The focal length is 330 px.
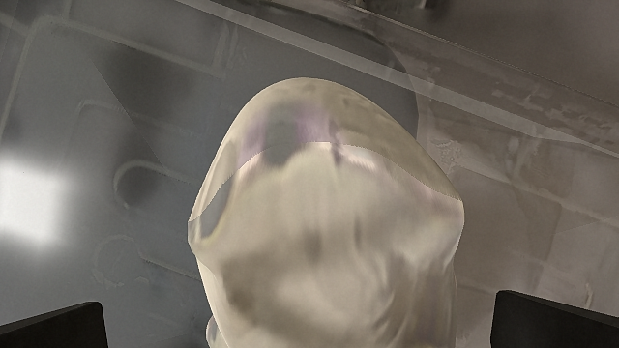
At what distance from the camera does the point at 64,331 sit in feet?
0.205

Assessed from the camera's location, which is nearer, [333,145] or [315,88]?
[333,145]

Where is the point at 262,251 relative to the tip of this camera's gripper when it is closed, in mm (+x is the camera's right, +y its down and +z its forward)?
(-11, -12, 18)

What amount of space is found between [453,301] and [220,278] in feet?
0.257

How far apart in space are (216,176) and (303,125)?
0.033 meters

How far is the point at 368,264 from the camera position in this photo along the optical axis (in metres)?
0.095

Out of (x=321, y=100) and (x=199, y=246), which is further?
(x=321, y=100)

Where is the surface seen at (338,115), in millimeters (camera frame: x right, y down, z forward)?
(10, -21, 117)

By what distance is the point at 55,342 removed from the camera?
0.198 ft

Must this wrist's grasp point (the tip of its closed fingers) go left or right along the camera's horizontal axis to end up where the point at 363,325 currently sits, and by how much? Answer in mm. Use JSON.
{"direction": "right", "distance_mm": 18}

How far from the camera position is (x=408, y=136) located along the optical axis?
0.130 metres

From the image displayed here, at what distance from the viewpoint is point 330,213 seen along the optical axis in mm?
98

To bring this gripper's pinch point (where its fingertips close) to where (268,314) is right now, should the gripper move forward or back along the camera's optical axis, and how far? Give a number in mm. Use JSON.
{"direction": "forward", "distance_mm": 18}

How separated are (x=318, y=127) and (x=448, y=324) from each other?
7.9 cm

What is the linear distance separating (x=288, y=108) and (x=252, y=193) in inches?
1.38

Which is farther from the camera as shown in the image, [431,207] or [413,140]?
[413,140]

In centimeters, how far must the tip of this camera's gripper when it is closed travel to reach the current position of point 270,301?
1.9

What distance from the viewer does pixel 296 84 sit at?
5.13 inches

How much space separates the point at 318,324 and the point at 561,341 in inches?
2.20

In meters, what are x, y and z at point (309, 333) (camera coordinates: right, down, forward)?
(0.000, 0.045, 0.092)

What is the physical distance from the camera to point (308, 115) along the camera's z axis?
0.371ft

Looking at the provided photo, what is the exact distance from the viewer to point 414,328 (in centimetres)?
10.4

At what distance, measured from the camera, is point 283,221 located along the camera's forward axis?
9.6 centimetres

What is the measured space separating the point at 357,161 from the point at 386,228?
0.88 inches

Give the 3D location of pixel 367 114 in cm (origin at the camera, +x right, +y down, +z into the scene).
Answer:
(2.2, -2.3, 12.6)
